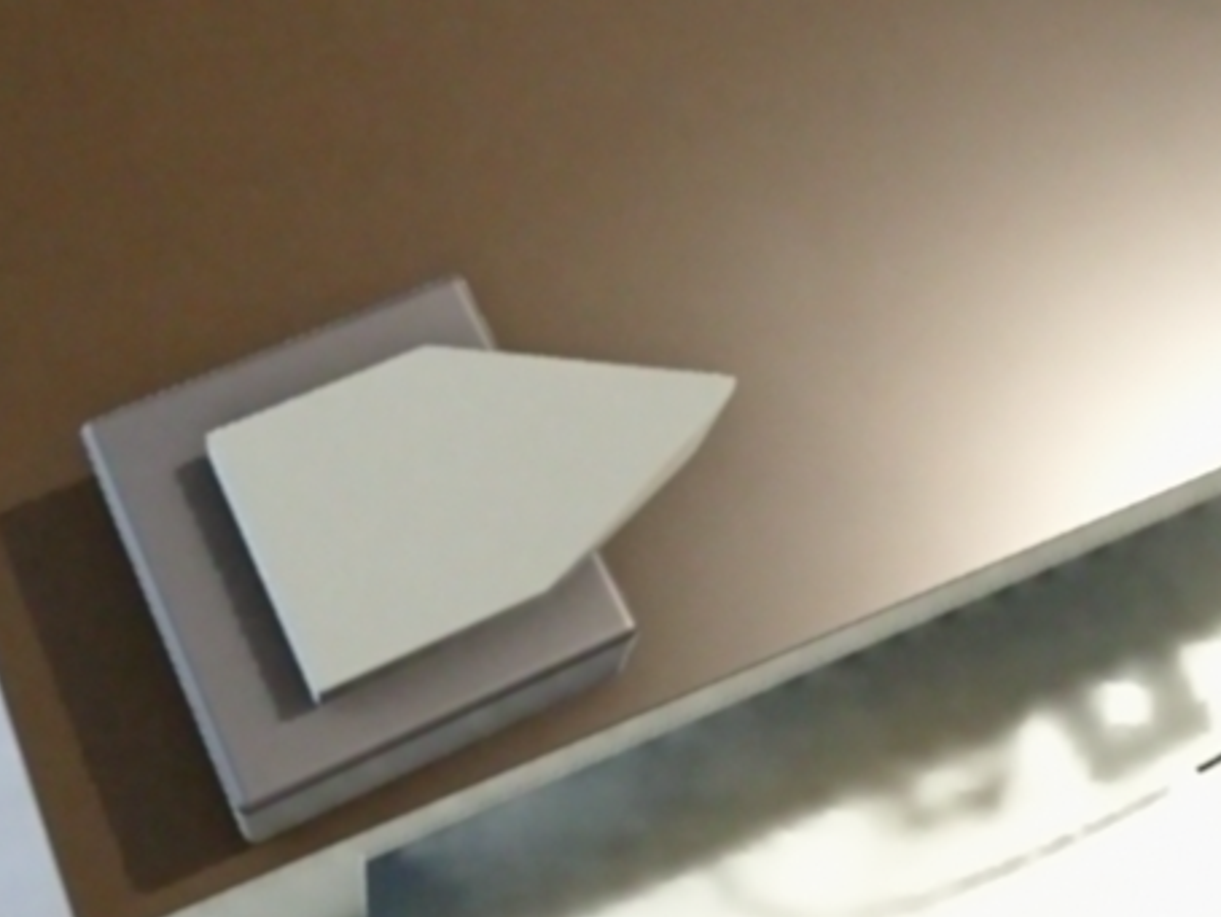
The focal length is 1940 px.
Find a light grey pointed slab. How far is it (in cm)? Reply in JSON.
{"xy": [353, 552], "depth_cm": 43.2}
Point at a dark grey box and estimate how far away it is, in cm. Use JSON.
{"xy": [154, 496], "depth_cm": 44.9}
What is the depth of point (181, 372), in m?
0.506
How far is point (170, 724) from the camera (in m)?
0.466
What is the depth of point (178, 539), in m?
0.445
